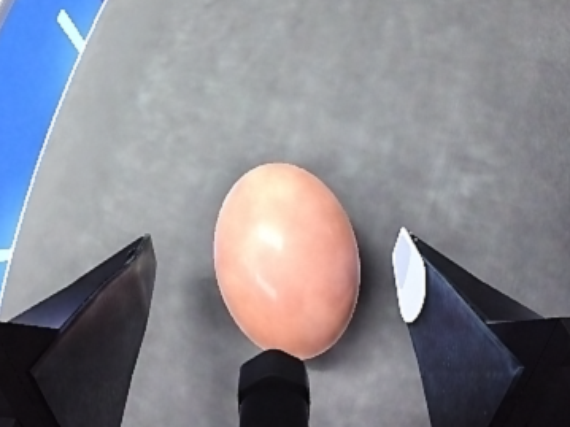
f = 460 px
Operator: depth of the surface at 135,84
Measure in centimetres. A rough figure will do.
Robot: 16 cm
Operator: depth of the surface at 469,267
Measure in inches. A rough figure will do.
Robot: 6 in
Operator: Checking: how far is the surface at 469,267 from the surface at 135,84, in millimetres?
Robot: 139 mm
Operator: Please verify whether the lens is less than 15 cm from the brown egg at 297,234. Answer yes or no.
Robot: yes
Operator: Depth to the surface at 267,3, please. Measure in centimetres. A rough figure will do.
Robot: 17 cm
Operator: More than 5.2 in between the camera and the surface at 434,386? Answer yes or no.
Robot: no
